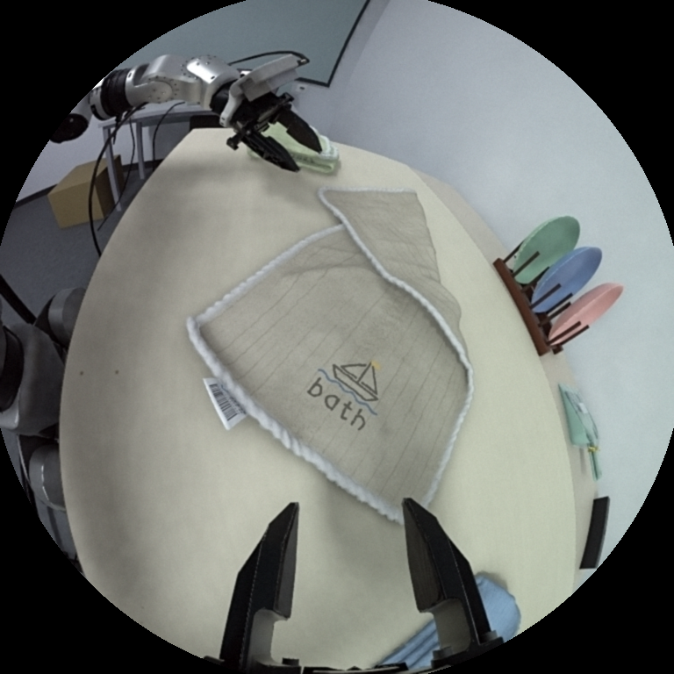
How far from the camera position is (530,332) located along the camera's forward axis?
13.35 inches

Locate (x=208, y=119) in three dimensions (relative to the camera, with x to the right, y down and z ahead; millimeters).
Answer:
(-763, -1289, 859)

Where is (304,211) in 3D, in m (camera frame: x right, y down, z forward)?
(-0.041, -0.158, 0.272)

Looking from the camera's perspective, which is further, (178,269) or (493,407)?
(493,407)

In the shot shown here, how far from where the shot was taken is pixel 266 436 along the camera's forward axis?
0.142m

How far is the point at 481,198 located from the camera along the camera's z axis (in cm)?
57.6

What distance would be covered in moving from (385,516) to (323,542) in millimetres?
49

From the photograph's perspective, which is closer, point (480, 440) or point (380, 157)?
point (480, 440)

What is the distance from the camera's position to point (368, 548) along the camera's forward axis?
0.122m

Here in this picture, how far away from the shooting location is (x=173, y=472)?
10.9cm

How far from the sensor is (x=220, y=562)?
0.089 meters

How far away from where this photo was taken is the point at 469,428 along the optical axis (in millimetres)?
197

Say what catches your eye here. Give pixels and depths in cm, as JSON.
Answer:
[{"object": "dark brown plate rack", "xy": [529, 320], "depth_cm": 34.1}, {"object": "green dustpan", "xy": [583, 419], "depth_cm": 24.8}, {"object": "grey beige towel", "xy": [328, 384], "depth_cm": 16.9}]

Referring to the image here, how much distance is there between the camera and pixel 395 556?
0.121 metres

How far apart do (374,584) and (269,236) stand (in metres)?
0.325

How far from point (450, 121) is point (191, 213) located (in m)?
0.980

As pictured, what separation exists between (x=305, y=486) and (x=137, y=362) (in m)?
0.146

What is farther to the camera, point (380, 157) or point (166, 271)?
point (380, 157)
